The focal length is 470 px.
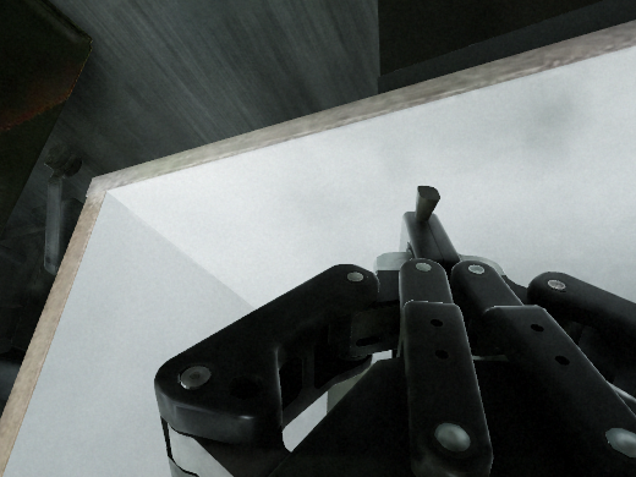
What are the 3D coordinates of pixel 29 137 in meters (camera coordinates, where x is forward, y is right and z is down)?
(0.656, -0.404, -0.142)

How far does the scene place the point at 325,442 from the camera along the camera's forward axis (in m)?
0.075

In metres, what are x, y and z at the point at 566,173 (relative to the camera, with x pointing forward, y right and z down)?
(0.204, 0.108, -0.029)

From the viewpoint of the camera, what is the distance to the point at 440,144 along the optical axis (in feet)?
0.635

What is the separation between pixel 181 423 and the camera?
0.270 ft

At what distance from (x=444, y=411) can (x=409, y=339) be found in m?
0.018

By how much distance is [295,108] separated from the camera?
896 millimetres

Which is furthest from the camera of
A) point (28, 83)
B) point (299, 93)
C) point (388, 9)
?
point (299, 93)

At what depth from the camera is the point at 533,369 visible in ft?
0.273

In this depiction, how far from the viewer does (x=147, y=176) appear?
223 mm

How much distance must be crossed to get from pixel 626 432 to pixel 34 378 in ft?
0.638

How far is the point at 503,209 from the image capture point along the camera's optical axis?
0.229m

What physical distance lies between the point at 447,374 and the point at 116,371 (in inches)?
7.28

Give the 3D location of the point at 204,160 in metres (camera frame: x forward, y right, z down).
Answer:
(0.211, -0.051, -0.035)

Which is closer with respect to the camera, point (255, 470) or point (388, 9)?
point (255, 470)

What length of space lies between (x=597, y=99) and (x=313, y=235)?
0.144 meters

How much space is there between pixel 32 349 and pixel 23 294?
1109mm

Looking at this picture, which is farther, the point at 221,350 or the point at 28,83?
the point at 28,83

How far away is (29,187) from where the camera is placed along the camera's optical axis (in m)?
1.158

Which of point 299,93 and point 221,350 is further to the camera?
point 299,93

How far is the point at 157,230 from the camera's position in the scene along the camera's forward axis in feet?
0.855

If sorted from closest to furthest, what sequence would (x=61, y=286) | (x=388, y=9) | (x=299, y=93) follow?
(x=61, y=286) < (x=388, y=9) < (x=299, y=93)

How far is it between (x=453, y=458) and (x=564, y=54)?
0.149m
